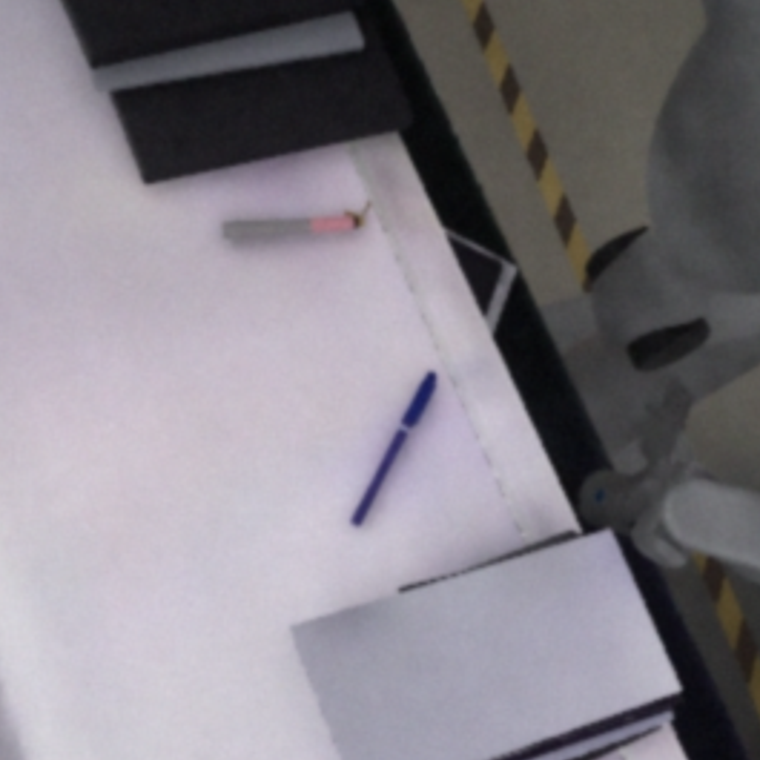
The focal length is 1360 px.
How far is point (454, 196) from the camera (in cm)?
174.0
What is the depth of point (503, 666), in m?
0.97
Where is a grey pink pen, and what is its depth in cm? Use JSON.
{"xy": [265, 228], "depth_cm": 108.0}
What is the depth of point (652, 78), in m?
2.92
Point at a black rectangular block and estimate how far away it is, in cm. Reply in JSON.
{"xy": [325, 32], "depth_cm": 113.0}
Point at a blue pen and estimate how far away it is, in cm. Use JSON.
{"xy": [394, 448], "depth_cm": 105.5}
